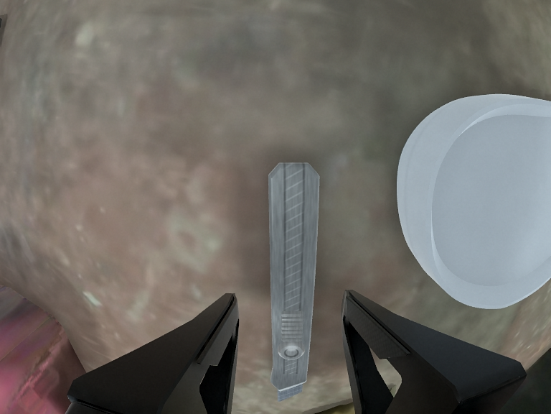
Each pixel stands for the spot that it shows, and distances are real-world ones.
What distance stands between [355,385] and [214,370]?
5.2 cm

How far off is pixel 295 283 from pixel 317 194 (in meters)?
0.04

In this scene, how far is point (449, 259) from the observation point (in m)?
0.10

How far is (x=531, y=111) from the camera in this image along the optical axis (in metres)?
0.07

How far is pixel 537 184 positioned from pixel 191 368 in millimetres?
153

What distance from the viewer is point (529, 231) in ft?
0.31

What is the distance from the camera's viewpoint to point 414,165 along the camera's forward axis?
9.3cm

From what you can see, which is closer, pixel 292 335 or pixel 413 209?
pixel 413 209

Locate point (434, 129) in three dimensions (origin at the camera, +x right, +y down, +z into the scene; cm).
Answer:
(5.9, -2.8, 8.7)

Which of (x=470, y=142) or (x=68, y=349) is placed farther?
(x=68, y=349)

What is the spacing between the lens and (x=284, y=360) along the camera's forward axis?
0.464 ft

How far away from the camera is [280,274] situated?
4.85 inches

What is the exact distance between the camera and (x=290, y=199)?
11.2 cm

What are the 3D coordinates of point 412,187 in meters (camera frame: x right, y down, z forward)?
(0.052, -0.007, 0.094)

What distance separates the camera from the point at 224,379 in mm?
84

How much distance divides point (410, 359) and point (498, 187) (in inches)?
3.27

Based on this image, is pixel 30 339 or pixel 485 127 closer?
pixel 485 127
